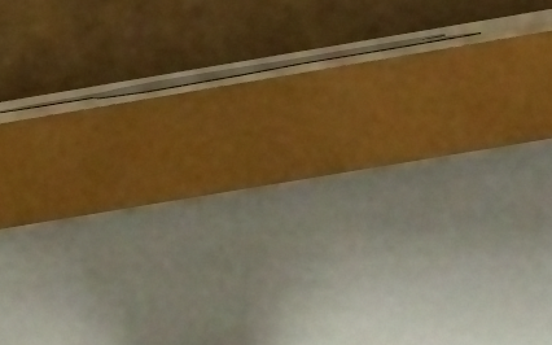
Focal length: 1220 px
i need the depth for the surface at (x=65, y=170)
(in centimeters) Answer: 19.5
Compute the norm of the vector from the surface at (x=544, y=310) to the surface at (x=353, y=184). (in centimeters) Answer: 5.0
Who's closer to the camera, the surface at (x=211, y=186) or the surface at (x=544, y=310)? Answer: surface at (x=211, y=186)
